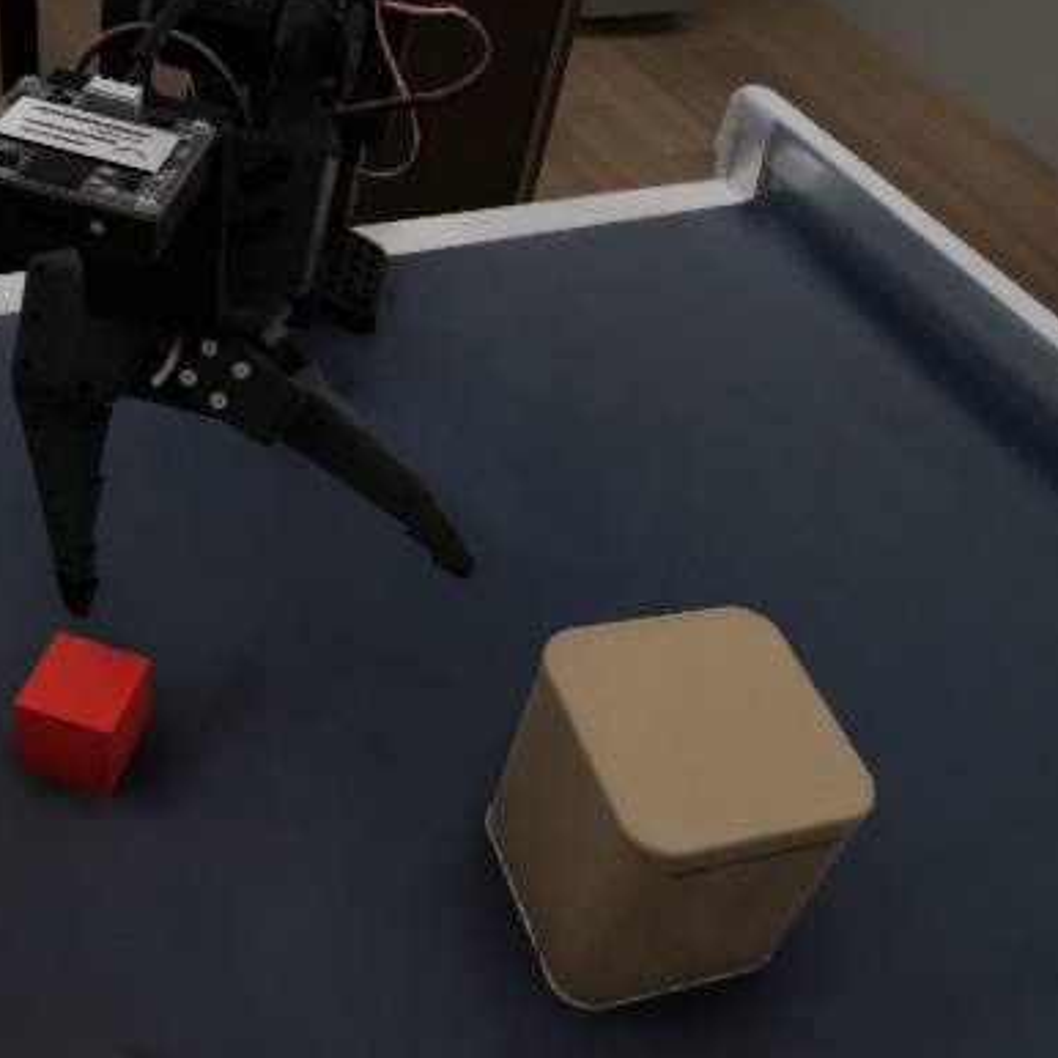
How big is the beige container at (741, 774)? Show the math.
Real size ≈ 11.1 cm
Edges: (607, 625), (746, 972)
Size in pixels = √((746 − 607)² + (972 − 625)²) = 374 px
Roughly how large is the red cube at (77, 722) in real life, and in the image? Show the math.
Real size ≈ 4.1 cm
Edges: (60, 777), (102, 644)
Size in pixels = √((102 − 60)² + (777 − 644)²) = 139 px
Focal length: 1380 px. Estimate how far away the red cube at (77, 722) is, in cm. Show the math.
Depth = focal length × real size / size in pixels = 1380 × 4.1 / 139 = 40.7 cm
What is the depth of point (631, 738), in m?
0.356
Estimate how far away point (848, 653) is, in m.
0.510
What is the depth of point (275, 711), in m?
0.441
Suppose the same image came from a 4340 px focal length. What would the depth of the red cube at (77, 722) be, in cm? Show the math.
Depth = focal length × real size / size in pixels = 4340 × 4.1 / 139 = 128.0 cm
